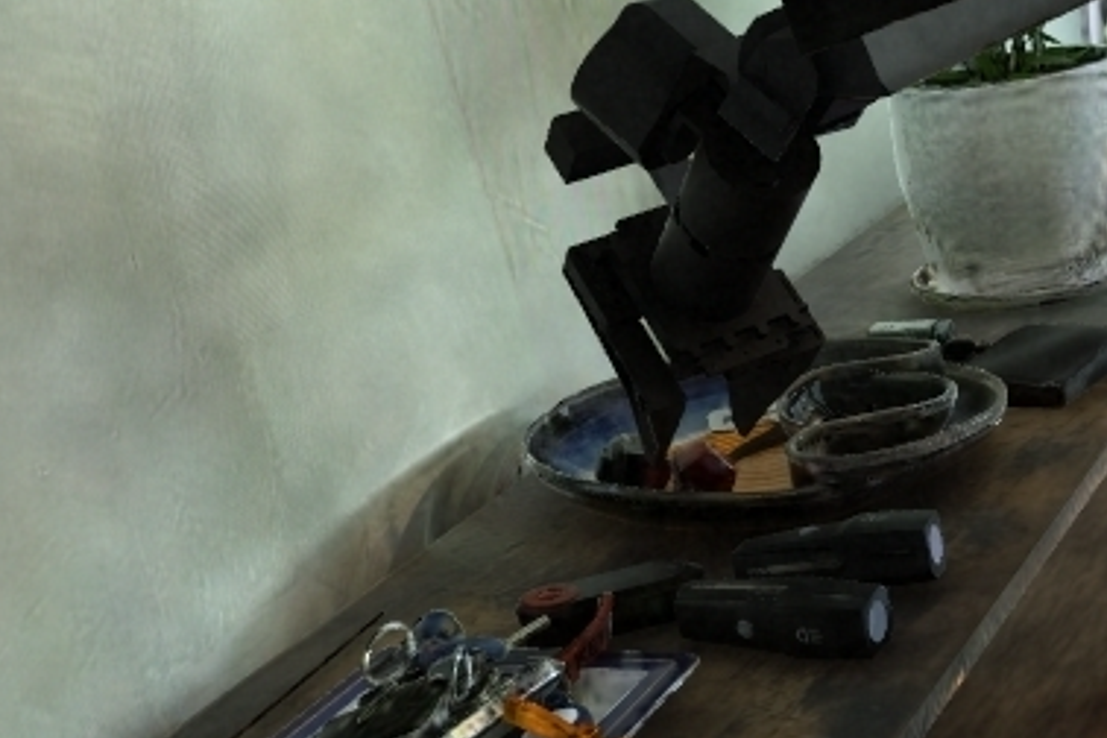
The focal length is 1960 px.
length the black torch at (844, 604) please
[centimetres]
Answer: 10.4
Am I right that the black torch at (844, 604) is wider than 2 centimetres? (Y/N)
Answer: Y
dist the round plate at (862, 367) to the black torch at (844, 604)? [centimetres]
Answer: 31.7
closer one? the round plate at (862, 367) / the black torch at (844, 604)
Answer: black torch
